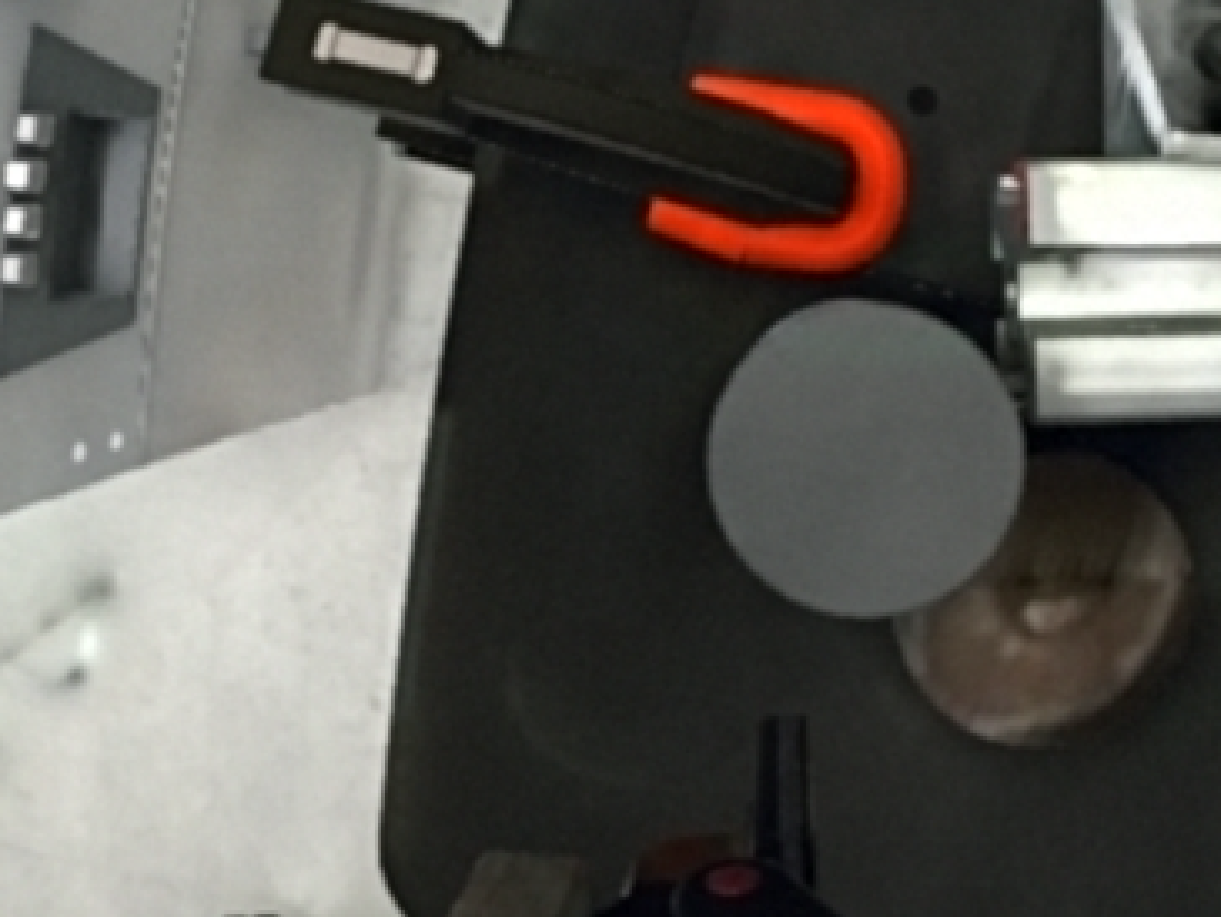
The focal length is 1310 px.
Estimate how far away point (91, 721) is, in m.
1.01
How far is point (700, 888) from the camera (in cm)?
12.1
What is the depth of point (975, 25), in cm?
21.5
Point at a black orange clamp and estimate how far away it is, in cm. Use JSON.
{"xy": [767, 152], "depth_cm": 19.8}
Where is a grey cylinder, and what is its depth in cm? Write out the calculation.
Location: (901, 450)
Edges: (866, 302), (866, 618)
Apparent span = 618 − 302 = 316 px
Physical span ≈ 4.4 cm
Distance from the camera = focal length × physical span ÷ apparent span = 1310 × 4.4 ÷ 316 = 18.2 cm
